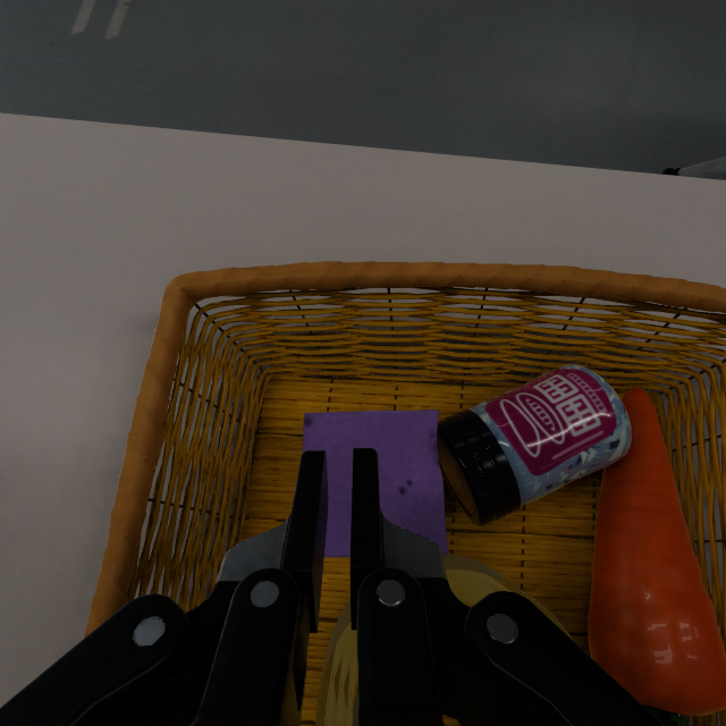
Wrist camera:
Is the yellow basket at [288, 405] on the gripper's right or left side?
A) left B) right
A

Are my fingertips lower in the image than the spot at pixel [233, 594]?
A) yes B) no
B

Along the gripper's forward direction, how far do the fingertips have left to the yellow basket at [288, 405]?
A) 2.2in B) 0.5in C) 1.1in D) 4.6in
D

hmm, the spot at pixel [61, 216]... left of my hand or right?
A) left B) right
A

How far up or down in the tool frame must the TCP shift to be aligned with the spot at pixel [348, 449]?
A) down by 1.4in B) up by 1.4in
A

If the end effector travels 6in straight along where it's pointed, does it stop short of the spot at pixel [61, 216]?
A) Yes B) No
A

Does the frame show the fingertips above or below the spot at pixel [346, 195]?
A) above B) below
B

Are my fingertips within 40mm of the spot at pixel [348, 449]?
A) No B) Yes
A

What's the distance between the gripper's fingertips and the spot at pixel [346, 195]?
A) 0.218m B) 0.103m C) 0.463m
A

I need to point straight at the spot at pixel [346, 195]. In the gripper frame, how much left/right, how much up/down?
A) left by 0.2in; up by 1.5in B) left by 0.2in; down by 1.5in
A

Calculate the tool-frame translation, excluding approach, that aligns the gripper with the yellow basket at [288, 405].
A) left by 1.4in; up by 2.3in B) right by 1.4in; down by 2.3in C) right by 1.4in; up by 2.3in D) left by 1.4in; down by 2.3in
D

